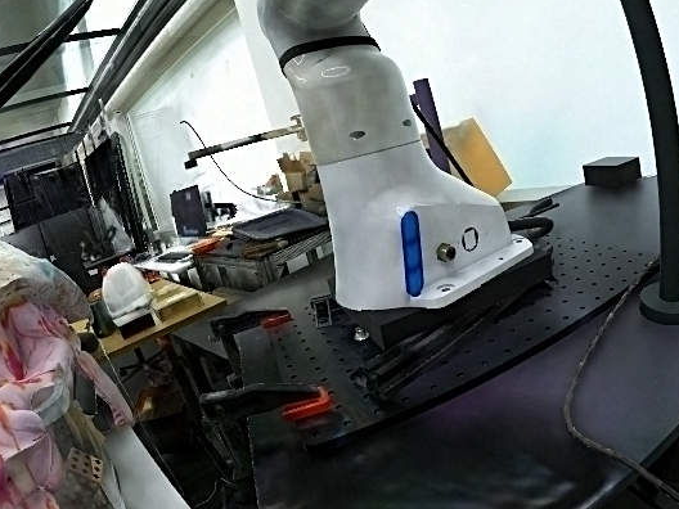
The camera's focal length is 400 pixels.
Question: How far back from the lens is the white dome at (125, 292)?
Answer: 1230 millimeters

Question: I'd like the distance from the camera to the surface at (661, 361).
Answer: 246 millimeters

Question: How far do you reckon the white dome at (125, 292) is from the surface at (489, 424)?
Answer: 1277 millimeters

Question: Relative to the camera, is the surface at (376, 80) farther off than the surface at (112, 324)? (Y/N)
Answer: N

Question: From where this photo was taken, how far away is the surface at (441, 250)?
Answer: 361 millimeters

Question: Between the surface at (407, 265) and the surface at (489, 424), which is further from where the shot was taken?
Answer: The surface at (407, 265)

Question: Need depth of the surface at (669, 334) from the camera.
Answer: 270 millimeters

